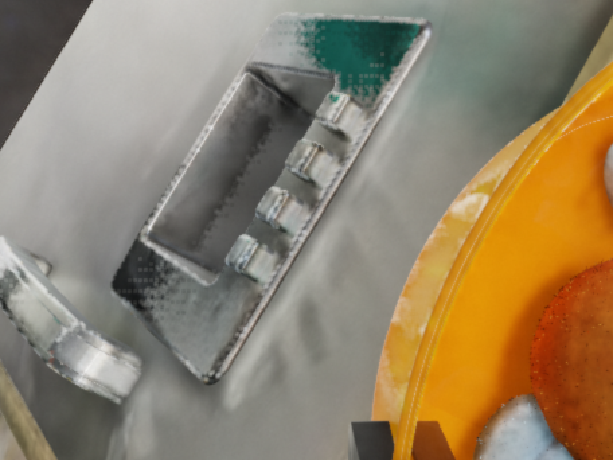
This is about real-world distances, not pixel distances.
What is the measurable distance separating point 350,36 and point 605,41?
0.127 meters

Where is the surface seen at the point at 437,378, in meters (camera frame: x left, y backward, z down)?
(-0.025, -0.195, 0.028)

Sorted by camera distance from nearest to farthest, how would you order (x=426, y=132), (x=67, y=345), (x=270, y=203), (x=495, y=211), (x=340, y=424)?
(x=495, y=211) < (x=340, y=424) < (x=426, y=132) < (x=270, y=203) < (x=67, y=345)

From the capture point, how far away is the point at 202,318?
0.344 m

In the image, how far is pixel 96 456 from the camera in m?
0.359

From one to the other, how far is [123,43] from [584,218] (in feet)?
1.447

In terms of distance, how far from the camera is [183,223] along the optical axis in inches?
16.85

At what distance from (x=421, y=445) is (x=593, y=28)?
0.150m

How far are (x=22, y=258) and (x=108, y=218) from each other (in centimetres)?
4.7

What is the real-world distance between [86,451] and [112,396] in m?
0.023

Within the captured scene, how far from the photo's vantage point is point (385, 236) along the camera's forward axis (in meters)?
0.292

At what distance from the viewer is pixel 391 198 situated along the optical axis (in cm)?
29.9

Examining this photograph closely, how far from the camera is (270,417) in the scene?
0.949 feet

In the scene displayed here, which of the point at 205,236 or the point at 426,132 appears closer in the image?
the point at 426,132

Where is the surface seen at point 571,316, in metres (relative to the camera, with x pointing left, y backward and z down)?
(-0.047, -0.182, 0.015)

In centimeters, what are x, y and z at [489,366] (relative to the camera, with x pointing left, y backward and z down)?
(-3.5, -20.0, 2.6)

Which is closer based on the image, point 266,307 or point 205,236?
point 266,307

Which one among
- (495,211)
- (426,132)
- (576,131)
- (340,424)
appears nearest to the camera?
(495,211)

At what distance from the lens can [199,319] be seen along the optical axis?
345 millimetres

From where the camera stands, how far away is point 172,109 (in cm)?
47.9

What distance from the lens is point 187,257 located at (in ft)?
1.408

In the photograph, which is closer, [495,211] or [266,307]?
[495,211]

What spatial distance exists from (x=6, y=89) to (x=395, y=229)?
118 millimetres
